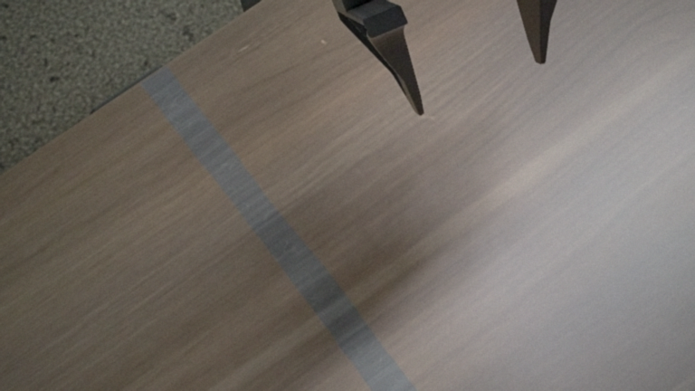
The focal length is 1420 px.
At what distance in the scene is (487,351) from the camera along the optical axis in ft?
2.944

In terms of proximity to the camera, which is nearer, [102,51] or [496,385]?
[496,385]

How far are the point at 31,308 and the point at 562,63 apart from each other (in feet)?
1.283

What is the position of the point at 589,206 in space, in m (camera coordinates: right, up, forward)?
(0.158, -0.007, 0.928)

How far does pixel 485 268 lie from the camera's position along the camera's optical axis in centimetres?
91.8

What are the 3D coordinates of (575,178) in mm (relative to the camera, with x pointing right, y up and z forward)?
(150, 11, 936)

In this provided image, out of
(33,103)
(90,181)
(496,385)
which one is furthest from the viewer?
(33,103)

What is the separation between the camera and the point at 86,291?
93.3 centimetres

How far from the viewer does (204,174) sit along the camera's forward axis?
3.141ft

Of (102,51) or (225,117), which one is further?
(102,51)

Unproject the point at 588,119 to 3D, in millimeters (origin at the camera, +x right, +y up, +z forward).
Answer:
(161, 51, 951)

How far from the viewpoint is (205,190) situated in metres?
0.953

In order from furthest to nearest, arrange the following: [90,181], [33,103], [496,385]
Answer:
[33,103]
[90,181]
[496,385]

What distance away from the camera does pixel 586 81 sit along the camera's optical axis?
962 millimetres

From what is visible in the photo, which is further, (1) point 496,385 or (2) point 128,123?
(2) point 128,123

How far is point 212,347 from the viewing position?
912mm

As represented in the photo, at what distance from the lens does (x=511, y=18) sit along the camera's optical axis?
3.227 ft

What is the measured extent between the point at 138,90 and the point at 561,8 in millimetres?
298

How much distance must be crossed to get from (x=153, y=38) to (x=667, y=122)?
45.36 inches

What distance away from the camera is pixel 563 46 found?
97.3 centimetres

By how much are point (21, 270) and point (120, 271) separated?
0.067 metres

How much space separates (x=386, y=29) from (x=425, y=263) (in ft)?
0.785
